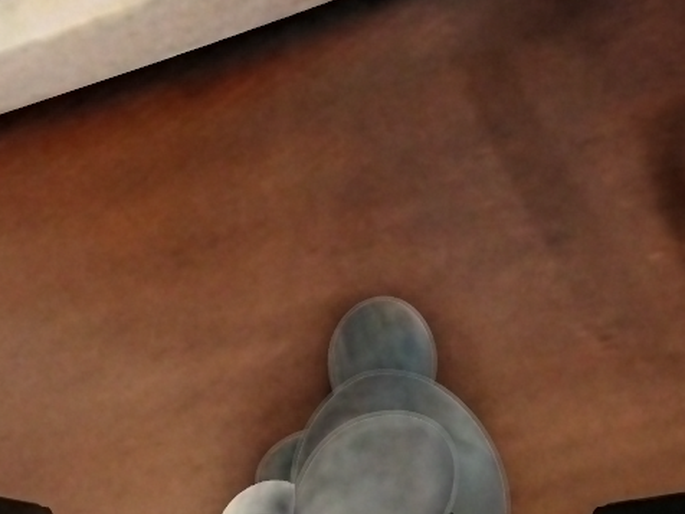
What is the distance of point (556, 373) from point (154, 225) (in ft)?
0.285

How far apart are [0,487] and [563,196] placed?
0.127m

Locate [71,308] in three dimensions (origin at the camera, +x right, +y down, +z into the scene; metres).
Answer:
(-0.058, 0.011, 0.135)

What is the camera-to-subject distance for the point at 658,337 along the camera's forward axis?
4.90 inches

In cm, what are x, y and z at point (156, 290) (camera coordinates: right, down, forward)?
(-3.9, 0.7, 13.5)

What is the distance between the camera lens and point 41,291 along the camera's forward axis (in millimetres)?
137

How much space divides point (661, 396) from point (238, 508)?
7.8 centimetres

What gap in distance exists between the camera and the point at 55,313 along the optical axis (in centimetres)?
13.5

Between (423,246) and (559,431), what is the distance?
1.69 inches

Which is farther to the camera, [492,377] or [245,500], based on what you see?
[492,377]

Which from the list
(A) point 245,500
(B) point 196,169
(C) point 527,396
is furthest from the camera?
(B) point 196,169

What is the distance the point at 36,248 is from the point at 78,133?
29 millimetres

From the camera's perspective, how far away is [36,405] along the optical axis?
128 mm

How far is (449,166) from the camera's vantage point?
14.0 centimetres

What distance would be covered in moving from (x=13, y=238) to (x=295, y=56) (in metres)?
0.076

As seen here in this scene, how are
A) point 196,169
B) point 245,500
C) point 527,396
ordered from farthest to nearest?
1. point 196,169
2. point 527,396
3. point 245,500

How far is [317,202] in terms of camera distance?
0.456 ft

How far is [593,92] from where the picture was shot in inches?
5.62

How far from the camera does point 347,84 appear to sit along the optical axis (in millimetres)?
148

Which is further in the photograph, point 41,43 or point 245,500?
point 41,43

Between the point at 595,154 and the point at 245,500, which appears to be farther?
the point at 595,154

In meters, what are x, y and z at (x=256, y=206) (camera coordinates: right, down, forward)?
(-0.018, -0.011, 0.140)

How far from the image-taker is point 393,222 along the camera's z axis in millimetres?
136
